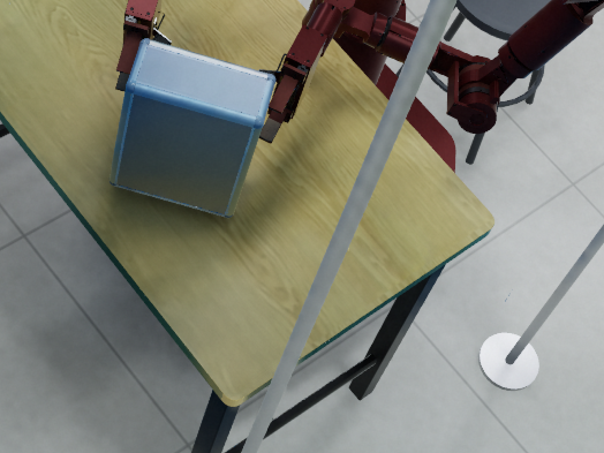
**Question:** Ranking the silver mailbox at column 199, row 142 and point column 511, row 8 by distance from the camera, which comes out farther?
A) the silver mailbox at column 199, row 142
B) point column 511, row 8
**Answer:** B)

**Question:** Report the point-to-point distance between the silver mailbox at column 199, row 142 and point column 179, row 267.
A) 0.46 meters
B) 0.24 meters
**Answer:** B)

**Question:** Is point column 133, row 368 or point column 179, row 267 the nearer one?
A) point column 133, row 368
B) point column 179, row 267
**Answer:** B)

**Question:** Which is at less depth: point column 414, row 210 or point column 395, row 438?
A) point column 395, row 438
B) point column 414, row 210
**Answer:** B)

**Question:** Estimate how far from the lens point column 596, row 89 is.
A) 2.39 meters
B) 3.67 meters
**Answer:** B)

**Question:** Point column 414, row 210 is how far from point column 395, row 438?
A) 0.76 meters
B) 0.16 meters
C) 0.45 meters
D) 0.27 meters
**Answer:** A)

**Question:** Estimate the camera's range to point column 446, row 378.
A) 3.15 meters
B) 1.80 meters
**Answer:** A)

